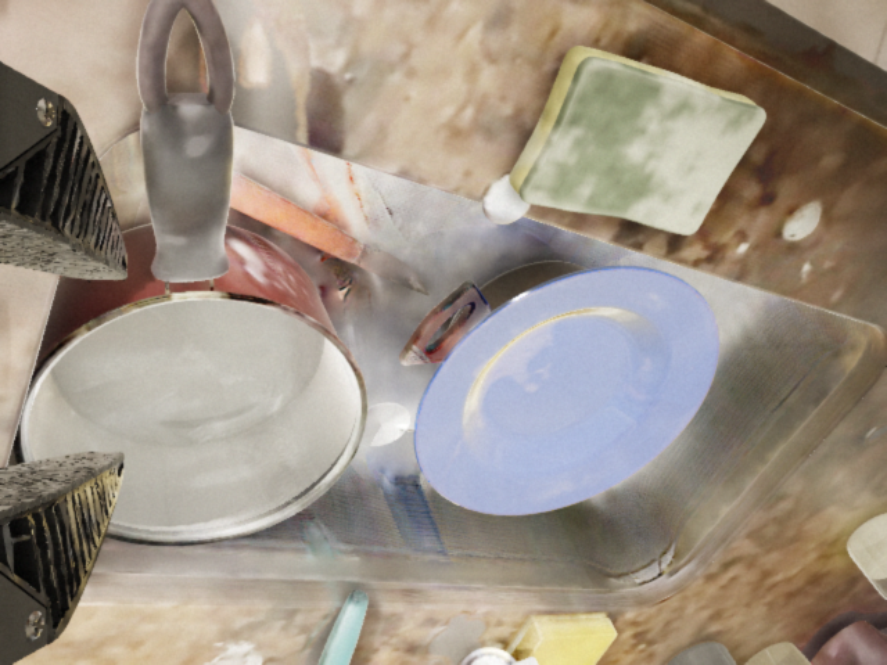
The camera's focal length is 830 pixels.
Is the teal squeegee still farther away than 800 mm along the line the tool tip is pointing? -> Nope.
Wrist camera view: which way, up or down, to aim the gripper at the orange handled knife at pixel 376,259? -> Up.
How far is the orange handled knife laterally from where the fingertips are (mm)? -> Right 14 mm.
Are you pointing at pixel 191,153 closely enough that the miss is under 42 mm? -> Nope.
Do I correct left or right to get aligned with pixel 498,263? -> Right.
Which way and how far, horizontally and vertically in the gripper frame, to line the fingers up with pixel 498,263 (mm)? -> Right 95 mm; up 73 mm.
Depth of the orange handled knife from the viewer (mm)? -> 554 mm.
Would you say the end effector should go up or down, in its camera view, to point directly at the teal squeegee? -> Down.
